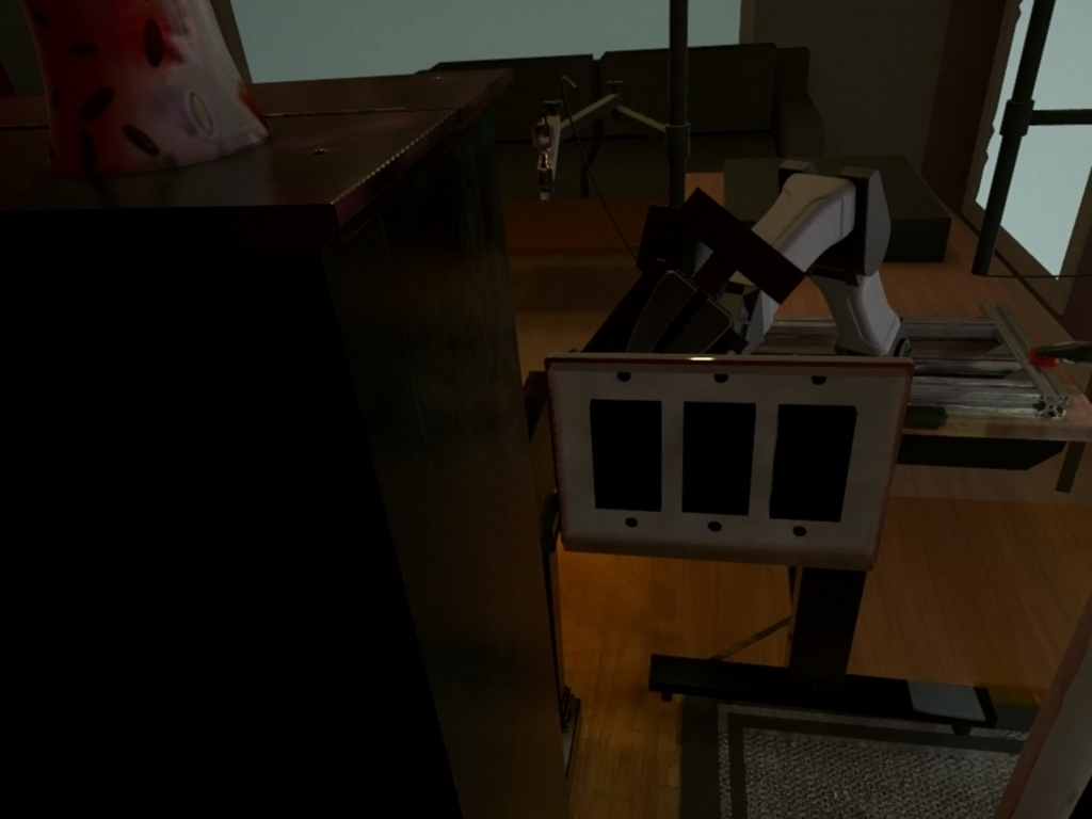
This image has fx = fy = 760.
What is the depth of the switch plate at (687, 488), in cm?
38.7
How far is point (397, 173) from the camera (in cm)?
45.6
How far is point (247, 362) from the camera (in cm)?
46.1
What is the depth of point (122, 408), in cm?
50.3
